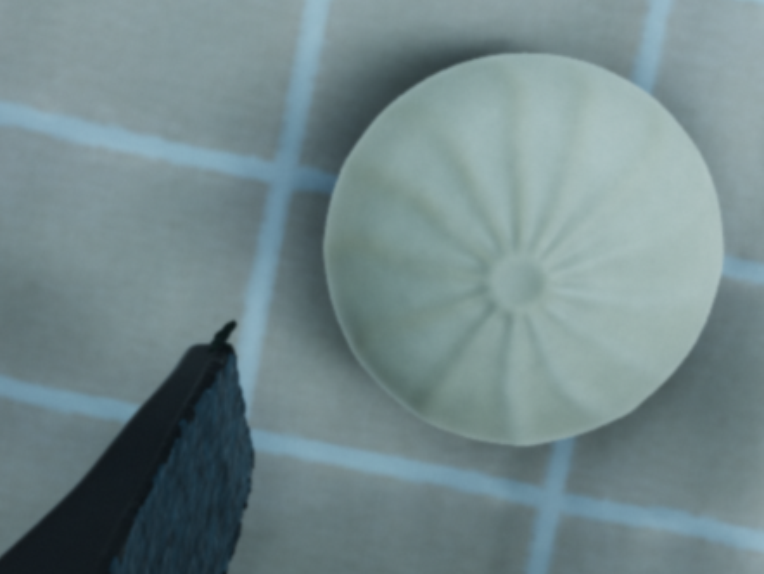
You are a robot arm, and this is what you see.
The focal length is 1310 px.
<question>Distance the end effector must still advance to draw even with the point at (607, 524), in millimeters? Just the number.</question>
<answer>12</answer>
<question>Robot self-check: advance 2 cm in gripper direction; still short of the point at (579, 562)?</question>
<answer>Nope.</answer>
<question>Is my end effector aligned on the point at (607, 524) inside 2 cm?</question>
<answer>Nope.</answer>
